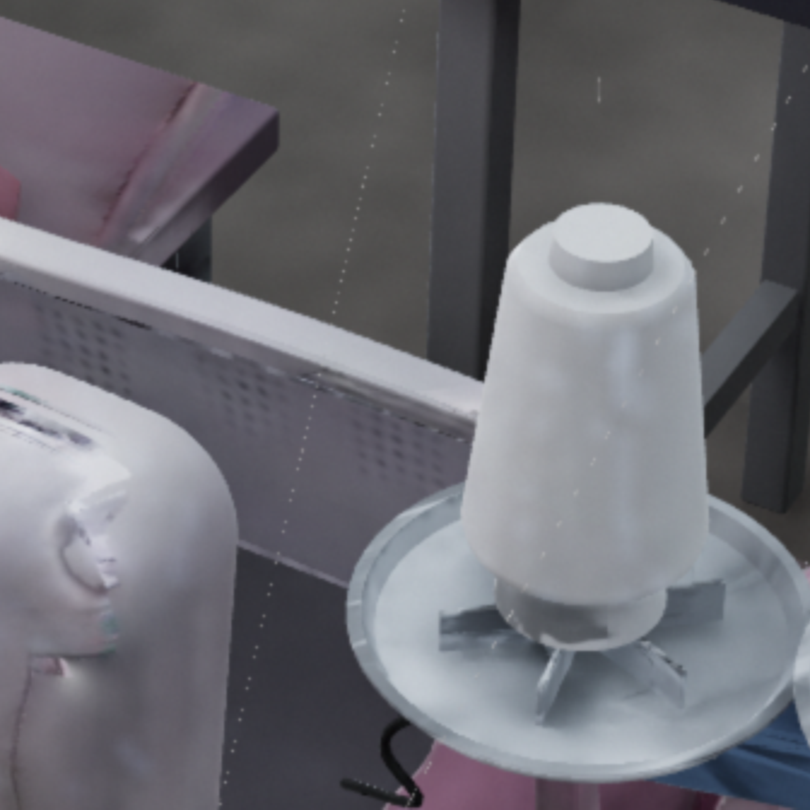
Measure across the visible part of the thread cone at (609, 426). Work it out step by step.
Physical size ≈ 6.0 cm
Endpoints: (477, 426), (703, 426)
Size in pixels = 703 - 477 = 226 px
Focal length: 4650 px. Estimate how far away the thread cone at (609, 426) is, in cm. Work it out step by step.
Depth = focal length × physical size / size in pixels = 4650 × 6.0 / 226 = 123.5 cm
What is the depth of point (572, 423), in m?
1.22
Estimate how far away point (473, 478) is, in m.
1.26
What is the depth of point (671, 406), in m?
1.23
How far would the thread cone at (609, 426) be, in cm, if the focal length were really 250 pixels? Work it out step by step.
Depth = focal length × physical size / size in pixels = 250 × 6.0 / 226 = 6.6 cm
